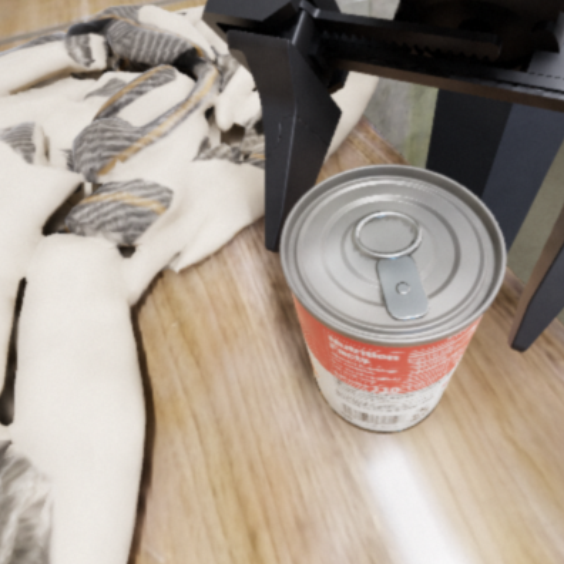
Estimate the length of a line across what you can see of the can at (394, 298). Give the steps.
Real size ≈ 6.2 cm
Endpoints: (280, 238), (469, 338)
Size in the image = √((469 − 280)² + (338 − 238)²) = 214 px
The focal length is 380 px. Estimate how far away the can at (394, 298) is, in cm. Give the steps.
Distance = focal length × real size / size in the image = 380 × 6.2 / 214 = 11.0 cm
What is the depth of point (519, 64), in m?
0.14
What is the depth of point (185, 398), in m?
0.19
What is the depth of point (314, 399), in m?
0.18
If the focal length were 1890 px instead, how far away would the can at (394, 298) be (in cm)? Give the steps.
Distance = focal length × real size / size in the image = 1890 × 6.2 / 214 = 54.8 cm
